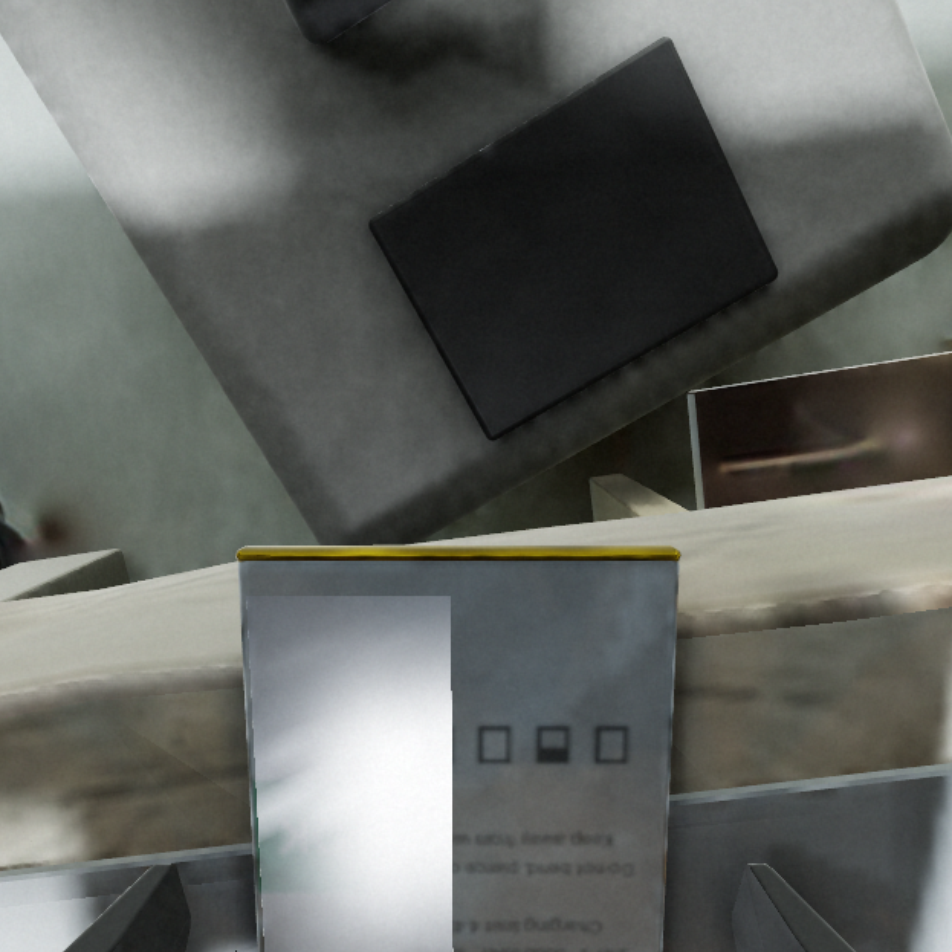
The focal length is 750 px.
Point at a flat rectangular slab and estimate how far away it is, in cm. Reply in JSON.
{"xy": [385, 839], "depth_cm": 11.7}
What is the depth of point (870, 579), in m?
0.121
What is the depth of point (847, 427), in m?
0.320
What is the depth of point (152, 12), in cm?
42.5
